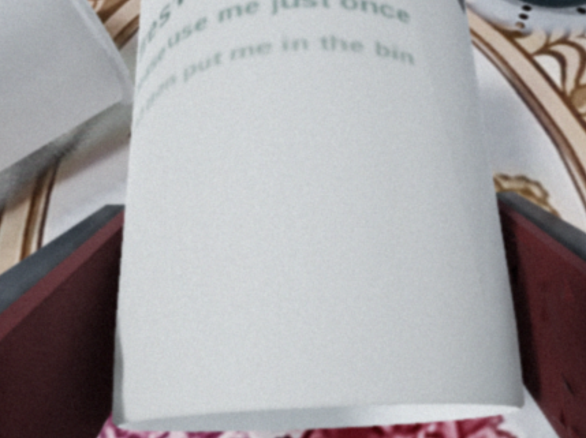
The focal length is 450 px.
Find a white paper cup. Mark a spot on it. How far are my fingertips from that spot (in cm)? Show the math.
Where the fingertips would meet: pixel (313, 259), depth ~ 8.0 cm
White paper cup: pixel (321, 269), depth ~ 4.1 cm
Forward = object depth - fingertip depth = 4.1 - 8.0 = -3.9 cm
Right of the fingertips ~ 0.1 cm
Down from the fingertips ~ 0.1 cm
Total distance = sqrt(forward**2 + right**2 + down**2) = sqrt((-3.9)**2 + 0.1**2 + 0.1**2) = 3.9 cm
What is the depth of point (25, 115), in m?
0.10
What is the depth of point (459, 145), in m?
0.05
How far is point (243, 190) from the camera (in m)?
0.04
